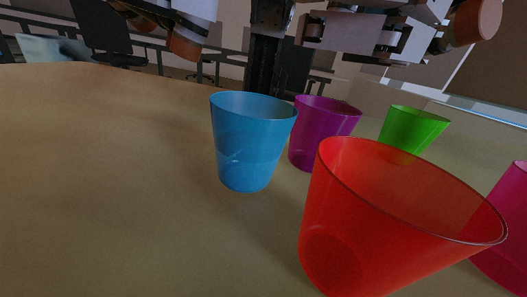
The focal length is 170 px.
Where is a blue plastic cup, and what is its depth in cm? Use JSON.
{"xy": [261, 135], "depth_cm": 12.8}
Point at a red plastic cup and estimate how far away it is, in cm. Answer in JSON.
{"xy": [429, 216], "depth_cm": 10.0}
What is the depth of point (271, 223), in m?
0.148
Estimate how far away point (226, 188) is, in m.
0.176
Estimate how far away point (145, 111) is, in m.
0.300
